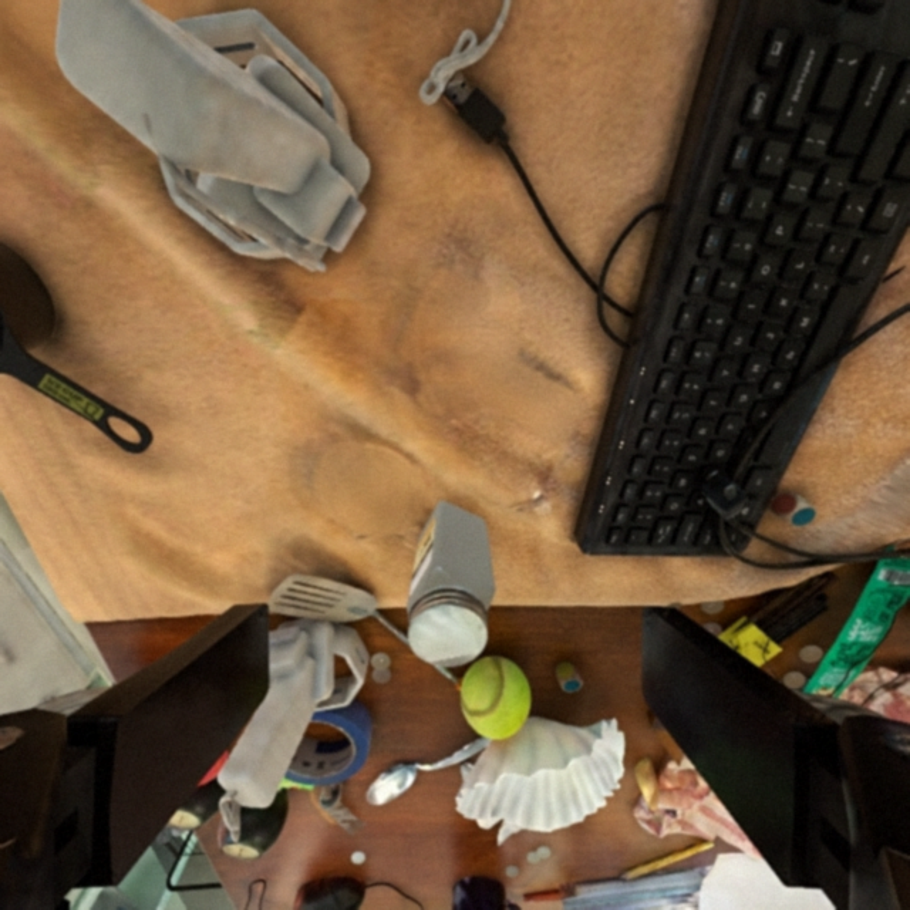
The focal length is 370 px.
Q: find the forward offset of the tennis ball at pixel <508, 691> from the fingertips along the approach axis
A: 216 millimetres
Q: What's the distance from the claw tips to the spatula at pixel <366, 605>?
A: 250 millimetres
Q: Gripper-to-tennis ball at pixel <508, 691> alignment offset, please.
A: right: 46 millimetres, down: 158 millimetres
Q: If you want to line up with the spot at pixel <846, 157>, is it a left or a right move?
A: right
Q: The light grey plastic gadget at pixel <292, 666>: how do the jaws need to move on all three axes to get there?
A: left: 129 millimetres, down: 124 millimetres, forward: 194 millimetres
Q: Is it the spot at pixel <421, 384> or the spot at pixel <754, 521> that's closer to the gripper fingers?
A: the spot at pixel <421, 384>
Q: How far in front of the end effector tip, along its axis, is the spot at pixel <846, 157>?
A: 91 millimetres
